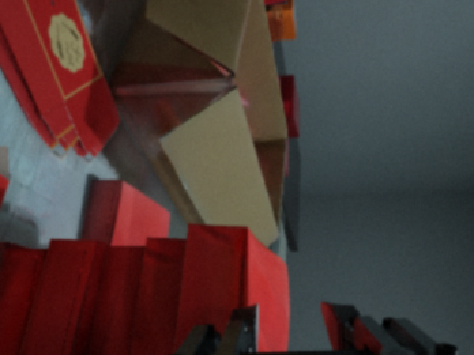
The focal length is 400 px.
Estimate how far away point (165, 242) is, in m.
0.307
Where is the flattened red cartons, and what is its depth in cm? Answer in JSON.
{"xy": [26, 4], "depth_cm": 41.4}
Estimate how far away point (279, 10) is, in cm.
158.3
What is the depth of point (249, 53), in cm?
80.8
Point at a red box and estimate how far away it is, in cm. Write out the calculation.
Pixel: (66, 280)
Edges: (35, 298), (96, 309)
Apparent span = √((96 - 35)² + (309 - 298)²) = 62 px
Real span ≈ 4.7 cm
Depth = focal length × real span / apparent span = 400 × 4.7 / 62 = 30.3 cm
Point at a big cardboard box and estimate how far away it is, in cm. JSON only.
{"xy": [228, 108], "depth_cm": 55.2}
